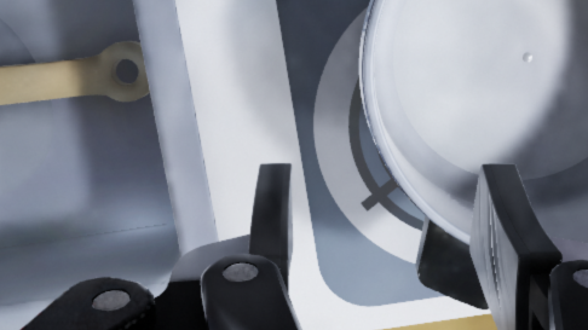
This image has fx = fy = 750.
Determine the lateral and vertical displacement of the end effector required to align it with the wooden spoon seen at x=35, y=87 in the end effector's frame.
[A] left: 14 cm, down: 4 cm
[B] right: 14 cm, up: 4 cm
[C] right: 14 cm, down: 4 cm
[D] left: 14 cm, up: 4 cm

A

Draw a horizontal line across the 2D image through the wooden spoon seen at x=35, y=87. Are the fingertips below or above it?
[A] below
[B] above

A

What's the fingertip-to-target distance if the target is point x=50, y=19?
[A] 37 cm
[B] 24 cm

B

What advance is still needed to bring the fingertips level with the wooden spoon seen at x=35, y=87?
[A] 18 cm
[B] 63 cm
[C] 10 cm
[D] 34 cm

A

